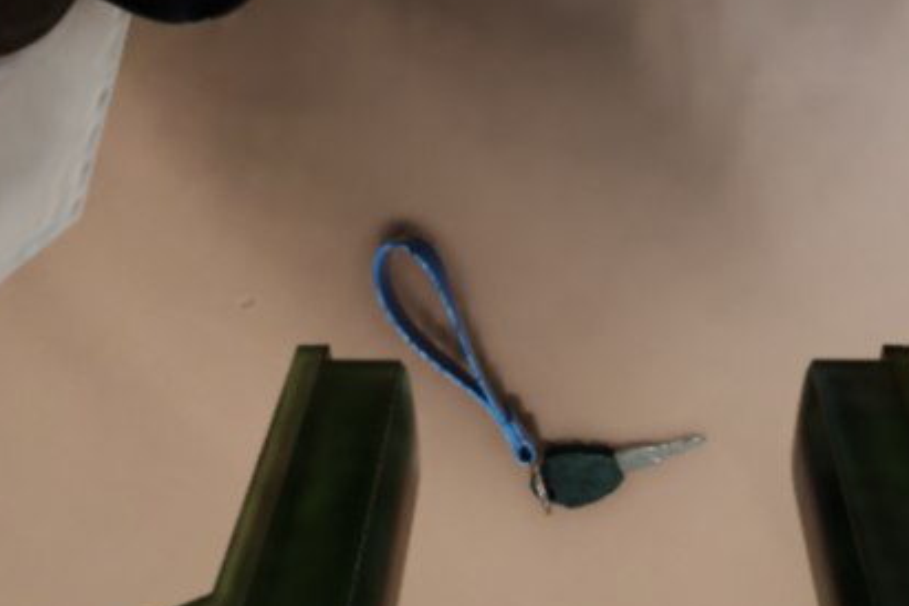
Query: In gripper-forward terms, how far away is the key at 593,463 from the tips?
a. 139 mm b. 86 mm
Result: a.
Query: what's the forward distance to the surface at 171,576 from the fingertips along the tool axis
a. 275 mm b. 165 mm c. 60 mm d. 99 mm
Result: b.
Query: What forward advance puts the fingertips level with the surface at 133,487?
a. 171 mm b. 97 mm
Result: a.
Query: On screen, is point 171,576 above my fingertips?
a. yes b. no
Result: b.
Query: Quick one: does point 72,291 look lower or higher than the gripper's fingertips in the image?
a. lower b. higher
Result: b.
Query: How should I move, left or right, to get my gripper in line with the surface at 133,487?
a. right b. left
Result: b.
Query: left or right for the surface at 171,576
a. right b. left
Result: b.
